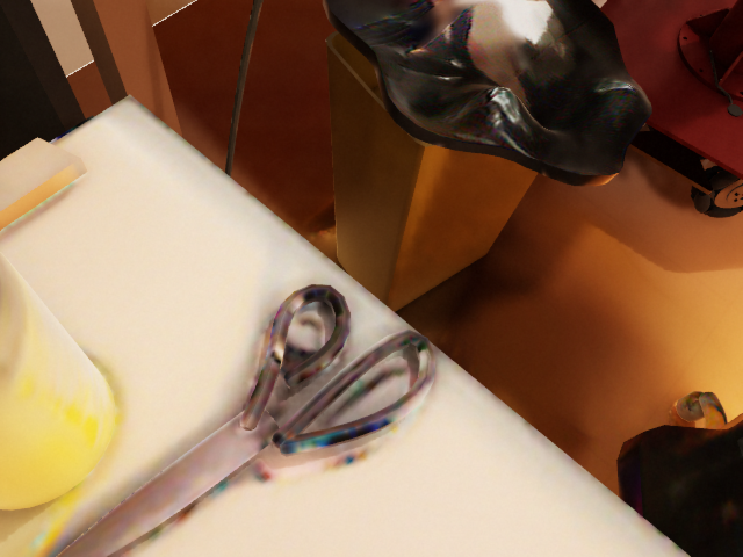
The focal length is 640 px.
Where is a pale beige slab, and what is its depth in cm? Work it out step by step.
Position in the image: (37, 176)
Endpoints: (12, 153), (44, 200)
Apparent size = √((44 - 12)² + (200 - 153)²) = 57 px
True size ≈ 3.1 cm
Depth = focal length × true size / apparent size = 640 × 3.1 / 57 = 34.8 cm
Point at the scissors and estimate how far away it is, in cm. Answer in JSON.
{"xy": [135, 510], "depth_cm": 27.5}
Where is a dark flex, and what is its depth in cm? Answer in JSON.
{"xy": [250, 29], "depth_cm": 49.0}
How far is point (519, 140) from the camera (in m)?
0.662
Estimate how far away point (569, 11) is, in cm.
81.7
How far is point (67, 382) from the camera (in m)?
0.236
